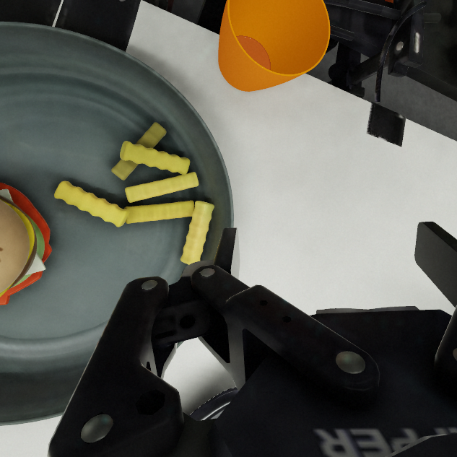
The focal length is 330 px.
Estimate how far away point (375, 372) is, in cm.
6.7
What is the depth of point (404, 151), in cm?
36.7
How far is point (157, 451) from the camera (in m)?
0.06
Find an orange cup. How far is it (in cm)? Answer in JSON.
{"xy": [285, 27], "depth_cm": 27.5}
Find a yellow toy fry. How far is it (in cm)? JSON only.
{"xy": [142, 214], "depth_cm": 24.9}
